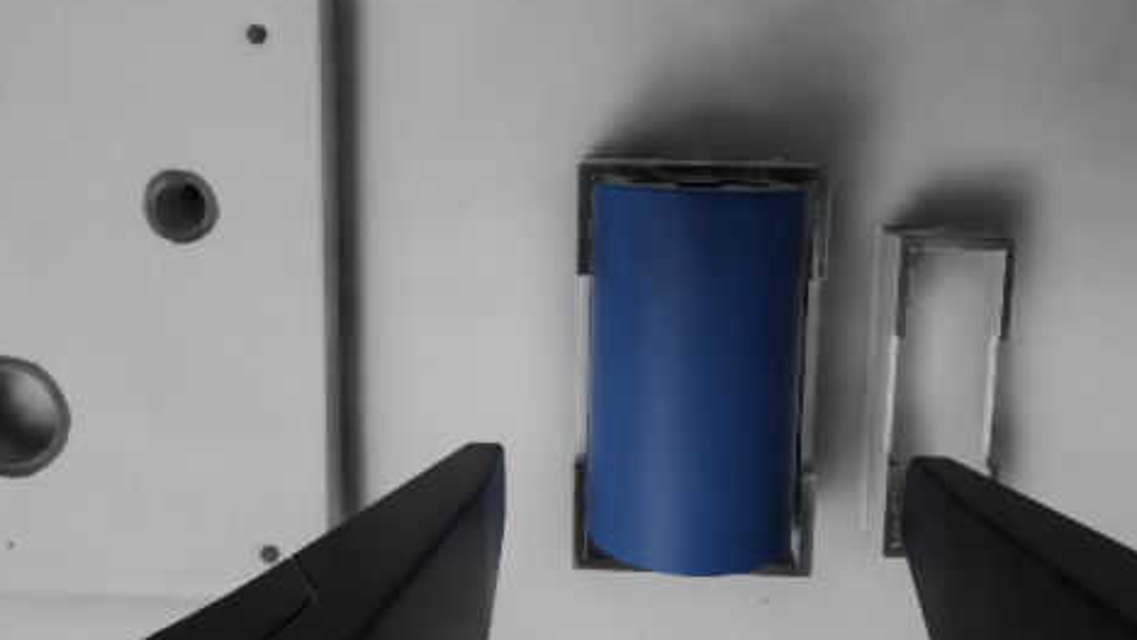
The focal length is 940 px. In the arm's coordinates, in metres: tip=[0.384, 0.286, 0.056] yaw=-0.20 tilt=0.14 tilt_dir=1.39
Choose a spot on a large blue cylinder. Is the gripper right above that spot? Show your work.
Large blue cylinder: pixel (709, 261)
Going straight down, the gripper lands at: (686, 418)
Error right in the picture ≈ 0.002 m
Error up in the picture ≈ 0.023 m
Picture right, in the arm's axes = (cos(yaw), sin(yaw)) = (cos(-0.20), sin(-0.20)) = (0.980, -0.199)
Picture up, in the arm's axes = (-sin(yaw), cos(yaw)) = (0.199, 0.980)
Move = error right × picture right + error up × picture up = 0.002 × (0.980, -0.199) + 0.023 × (0.199, 0.980) = (0.007, 0.022) m
Goal = tip + move = (0.384, 0.286) + (0.007, 0.022) = (0.391, 0.308) m
Distance to move = √(0.007² + 0.022²) = 0.023 m
Lined up (within 0.02 m)? 0.023 ≥ 0.02, so no
